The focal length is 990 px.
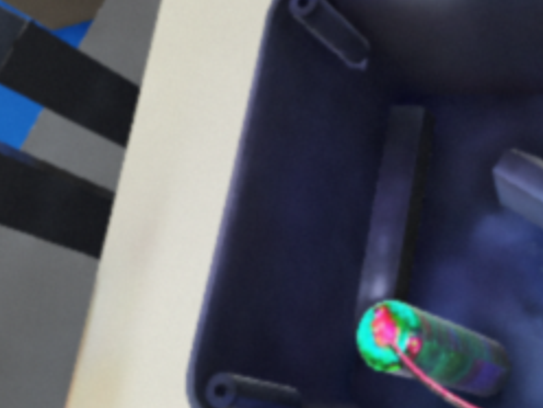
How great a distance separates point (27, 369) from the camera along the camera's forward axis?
1091mm

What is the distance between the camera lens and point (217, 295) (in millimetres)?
293

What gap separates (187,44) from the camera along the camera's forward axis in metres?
0.440

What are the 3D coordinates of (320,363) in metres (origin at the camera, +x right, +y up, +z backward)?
(0.017, -0.053, -0.333)

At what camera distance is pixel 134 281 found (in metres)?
0.418

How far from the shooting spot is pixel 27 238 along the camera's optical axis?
1.147 metres

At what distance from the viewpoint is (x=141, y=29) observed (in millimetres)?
1150

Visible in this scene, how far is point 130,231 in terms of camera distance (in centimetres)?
42.7

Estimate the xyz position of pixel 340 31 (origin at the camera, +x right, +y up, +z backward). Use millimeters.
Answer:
(23, 56, -317)

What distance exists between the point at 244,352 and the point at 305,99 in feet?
0.274

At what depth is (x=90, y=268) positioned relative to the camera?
108.6 centimetres

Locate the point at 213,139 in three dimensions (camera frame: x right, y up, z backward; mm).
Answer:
(-24, 27, -418)

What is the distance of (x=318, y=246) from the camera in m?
0.331
